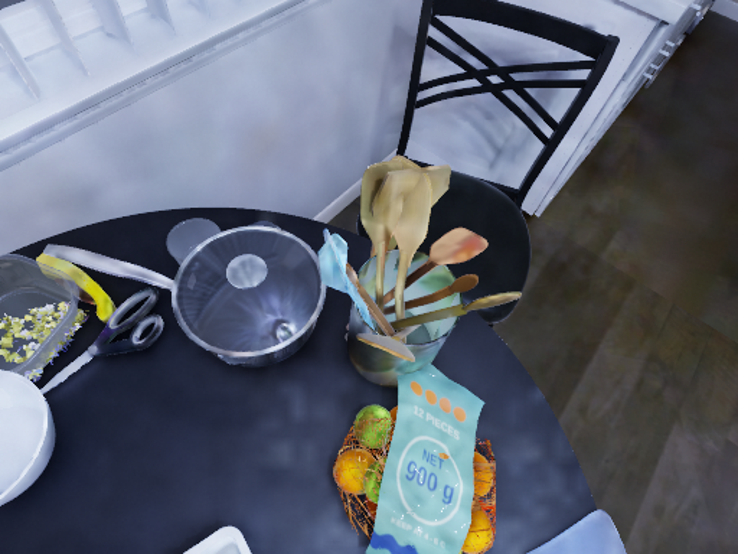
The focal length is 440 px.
### how far the cooking utensil @ (472, 243) from the chair @ (499, 205)
(in cm) Number only.
73.1

### I'm trying to figure out how much farther back the chair @ (499, 205) is than the small wooden spoon @ (469, 279). Any idea? (in cm) Number only.
68.4

### At what distance from the camera does the scissors @ (127, 345) appear? (in cm) Number only.
61.0

### Pixel (461, 354) — depth? (in cm) Number only.
66.6

### Work out how far the round cookware @ (252, 308) is from the camera's viewpoint. (in cm) Number only.
55.8

### Could you check which is nearer to the camera, pixel (87, 361) or the cooking utensil @ (472, 243)?
cooking utensil @ (472, 243)

### What's the distance to the wooden turner @ (421, 196) from the camera position? (in cm) Number only.
49.9

### Find the distance between the light tan utensil @ (387, 225) and the camera. (in cm) Number only.
52.5

